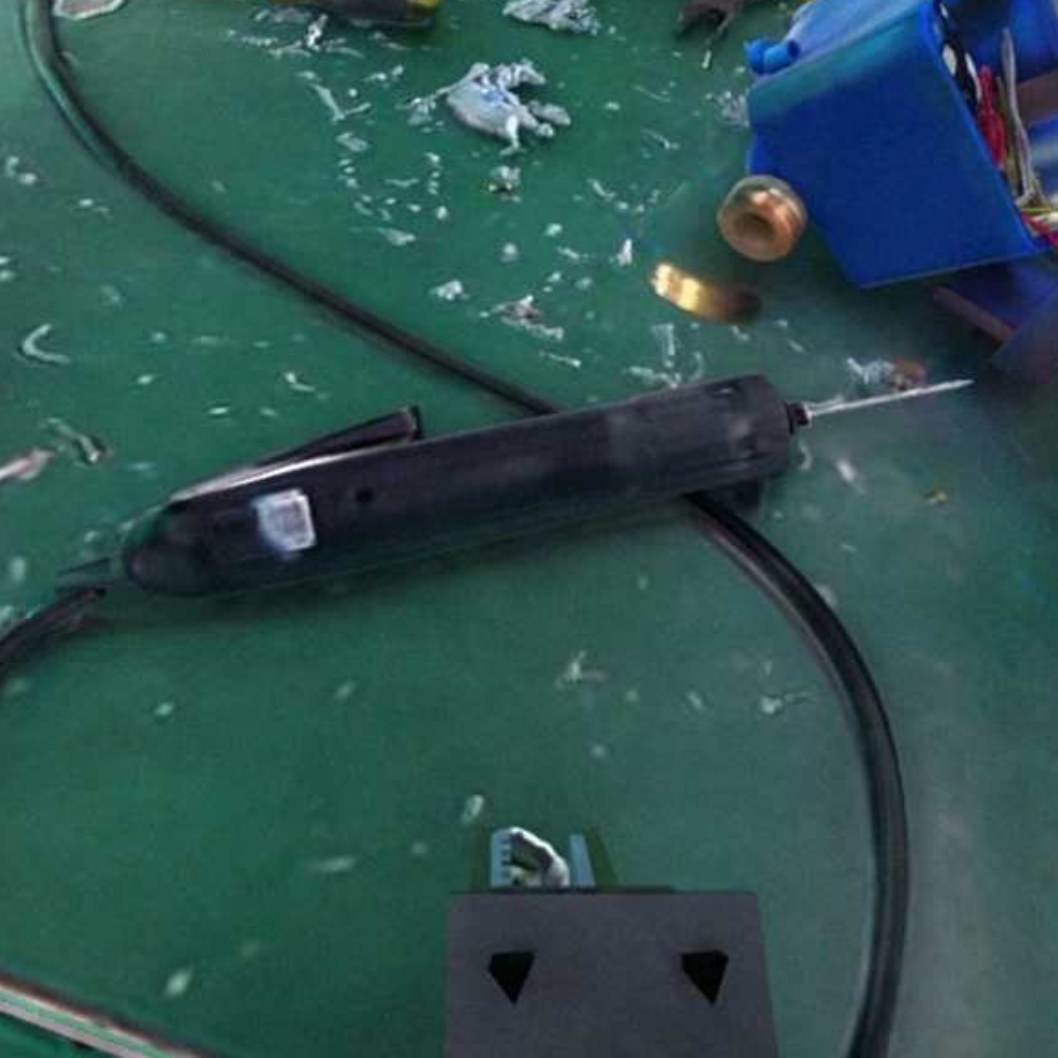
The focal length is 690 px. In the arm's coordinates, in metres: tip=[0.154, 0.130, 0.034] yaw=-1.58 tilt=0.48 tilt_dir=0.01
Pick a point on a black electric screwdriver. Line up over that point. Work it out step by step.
Black electric screwdriver: at (628, 460)
Where the gripper would land: (530, 872)
Gap right in the image ~ 0.030 m
Gap up in the image ~ 0.109 m
Image right, in the arm's axes = (cos(yaw), sin(yaw)) = (cos(-1.58), sin(-1.58)) = (-0.009, -1.000)
Image up, in the arm's axes = (-sin(yaw), cos(yaw)) = (1.000, -0.009)
Move = gap right * image right + gap up * image up = 0.030 * (-0.009, -1.000) + 0.109 * (1.000, -0.009) = (0.109, -0.031) m
New position = tip + move = (0.154, 0.130) + (0.109, -0.031) = (0.263, 0.099) m
Length of the move = sqrt(0.109**2 + (-0.031)**2) = 0.113 m
Already lined up (within 0.02 m)? 0.113 >= 0.02, so no
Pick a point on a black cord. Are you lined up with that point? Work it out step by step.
Black cord: at (892, 954)
Where the gripper would land: (530, 872)
Gap right in the image ~ 0.092 m
Gap up in the image ~ -0.017 m
Image right, in the arm's axes = (cos(yaw), sin(yaw)) = (cos(-1.58), sin(-1.58)) = (-0.009, -1.000)
Image up, in the arm's axes = (-sin(yaw), cos(yaw)) = (1.000, -0.009)
Move = gap right * image right + gap up * image up = 0.092 * (-0.009, -1.000) + (-0.017) * (1.000, -0.009) = (-0.018, -0.092) m
New position = tip + move = (0.154, 0.130) + (-0.018, -0.092) = (0.136, 0.038) m
Length of the move = sqrt((-0.018)**2 + (-0.092)**2) = 0.094 m
Lined up (within 0.02 m)? 0.094 >= 0.02, so no
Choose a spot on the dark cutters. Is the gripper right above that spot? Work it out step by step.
Dark cutters: at (729, 2)
Where the gripper would land: (530, 872)
Gap right in the image ~ 0.112 m
Gap up in the image ~ 0.398 m
Image right, in the arm's axes = (cos(yaw), sin(yaw)) = (cos(-1.58), sin(-1.58)) = (-0.009, -1.000)
Image up, in the arm's axes = (-sin(yaw), cos(yaw)) = (1.000, -0.009)
Move = gap right * image right + gap up * image up = 0.112 * (-0.009, -1.000) + 0.398 * (1.000, -0.009) = (0.397, -0.116) m
New position = tip + move = (0.154, 0.130) + (0.397, -0.116) = (0.551, 0.014) m
Length of the move = sqrt(0.397**2 + (-0.116)**2) = 0.414 m
Lined up (within 0.02 m)? 0.414 >= 0.02, so no
